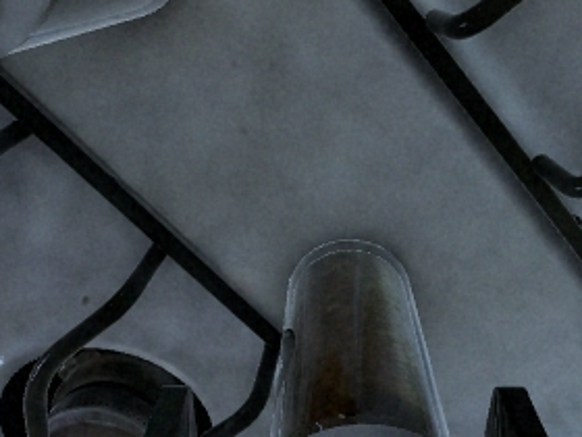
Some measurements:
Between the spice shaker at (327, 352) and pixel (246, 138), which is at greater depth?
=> pixel (246, 138)
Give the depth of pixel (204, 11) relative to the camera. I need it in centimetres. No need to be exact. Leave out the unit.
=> 15
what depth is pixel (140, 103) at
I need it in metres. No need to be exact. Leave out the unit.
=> 0.16
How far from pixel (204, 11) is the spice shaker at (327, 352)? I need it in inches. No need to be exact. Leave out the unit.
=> 4
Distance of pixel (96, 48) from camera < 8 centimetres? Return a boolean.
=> false
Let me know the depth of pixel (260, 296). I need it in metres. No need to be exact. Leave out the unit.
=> 0.19
